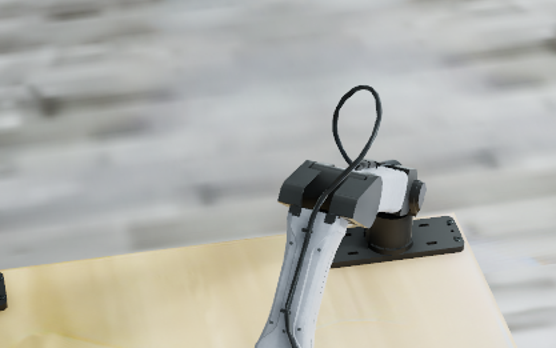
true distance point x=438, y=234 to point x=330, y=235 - 0.46 m
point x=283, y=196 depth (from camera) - 2.05 m
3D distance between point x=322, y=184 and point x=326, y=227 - 0.08 m
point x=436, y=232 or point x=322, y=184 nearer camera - Point x=322, y=184
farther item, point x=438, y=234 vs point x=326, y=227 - Point x=438, y=234
